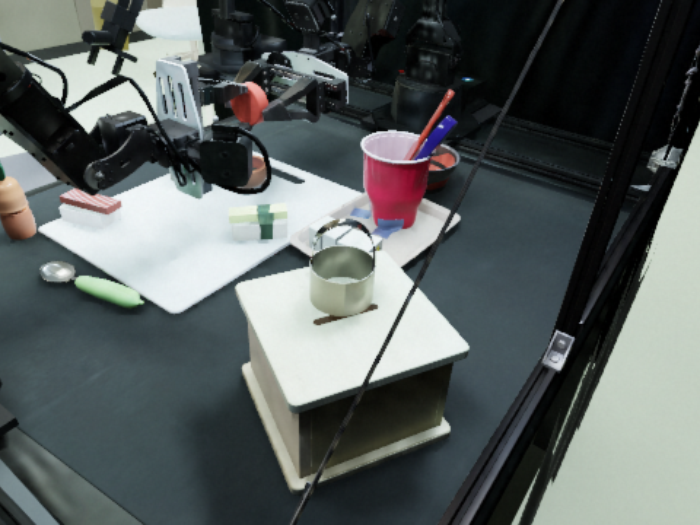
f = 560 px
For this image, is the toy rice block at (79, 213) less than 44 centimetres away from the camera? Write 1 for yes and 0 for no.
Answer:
0
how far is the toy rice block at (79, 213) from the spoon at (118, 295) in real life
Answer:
about 18.9 centimetres
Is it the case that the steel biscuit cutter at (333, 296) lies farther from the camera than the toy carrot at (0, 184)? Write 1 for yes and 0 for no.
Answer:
0
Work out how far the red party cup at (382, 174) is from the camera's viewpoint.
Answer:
about 71.6 centimetres
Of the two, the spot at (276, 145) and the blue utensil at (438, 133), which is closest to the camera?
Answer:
the blue utensil at (438, 133)
